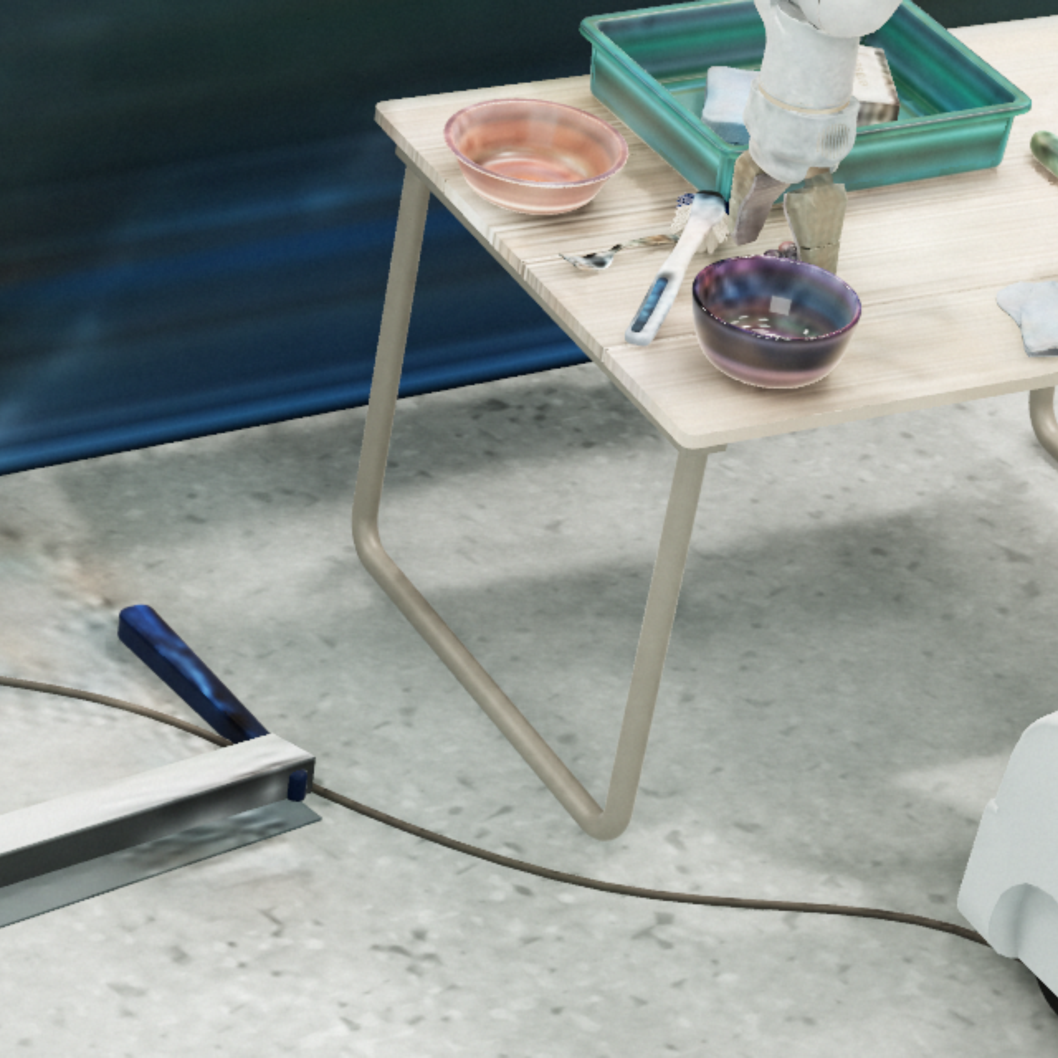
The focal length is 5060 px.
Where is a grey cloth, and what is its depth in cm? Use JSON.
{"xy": [1052, 321], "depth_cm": 427.8}
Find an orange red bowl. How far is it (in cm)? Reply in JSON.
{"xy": [554, 171], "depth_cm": 441.9}
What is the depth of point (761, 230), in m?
4.378
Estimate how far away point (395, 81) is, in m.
4.749
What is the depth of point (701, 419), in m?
4.091
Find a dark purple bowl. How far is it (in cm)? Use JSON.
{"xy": [756, 318], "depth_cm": 421.0}
